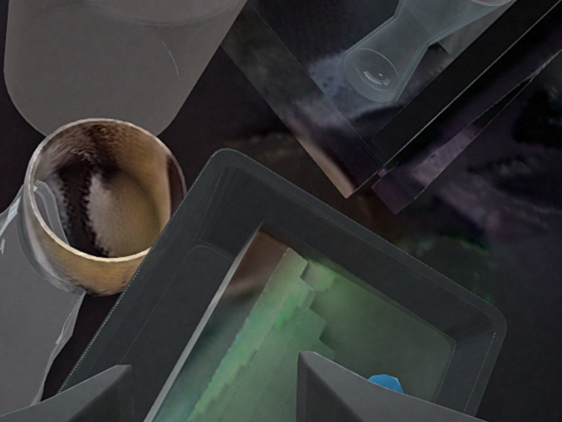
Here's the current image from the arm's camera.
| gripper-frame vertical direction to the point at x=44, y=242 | down |
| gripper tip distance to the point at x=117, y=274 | 6 in |
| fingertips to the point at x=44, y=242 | 6 in |
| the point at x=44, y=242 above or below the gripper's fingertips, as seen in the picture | above |
